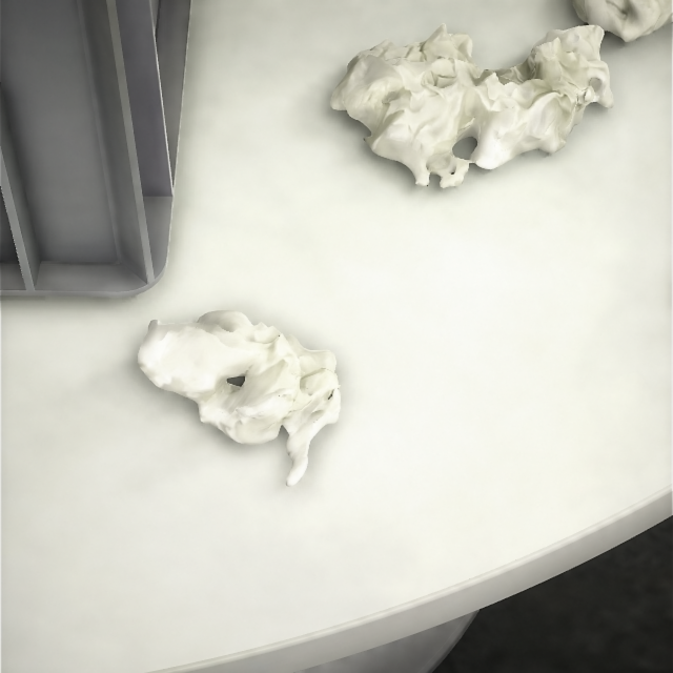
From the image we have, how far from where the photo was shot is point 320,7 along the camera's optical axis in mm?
767

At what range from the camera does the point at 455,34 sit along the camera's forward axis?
2.394ft

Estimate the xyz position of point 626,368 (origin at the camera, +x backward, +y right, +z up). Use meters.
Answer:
(-0.642, 0.111, -0.012)

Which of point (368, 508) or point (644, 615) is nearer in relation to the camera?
point (368, 508)

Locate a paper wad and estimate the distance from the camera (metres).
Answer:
(443, 94), 0.686 metres

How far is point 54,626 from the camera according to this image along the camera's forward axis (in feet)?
1.890

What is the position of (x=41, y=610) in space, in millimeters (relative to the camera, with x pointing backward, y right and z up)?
(-580, -102, -95)

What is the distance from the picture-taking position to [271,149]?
71.3cm

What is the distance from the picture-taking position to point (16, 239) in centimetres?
62.8

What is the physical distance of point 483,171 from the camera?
704mm

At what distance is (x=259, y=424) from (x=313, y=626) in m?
0.079

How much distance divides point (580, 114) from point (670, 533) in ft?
2.601

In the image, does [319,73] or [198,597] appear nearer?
[198,597]

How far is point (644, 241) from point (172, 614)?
24.9cm

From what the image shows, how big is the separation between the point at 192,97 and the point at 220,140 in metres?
0.029

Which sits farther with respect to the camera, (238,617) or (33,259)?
(33,259)

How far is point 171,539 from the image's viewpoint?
0.597 meters

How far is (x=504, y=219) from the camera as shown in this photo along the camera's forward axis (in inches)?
27.10
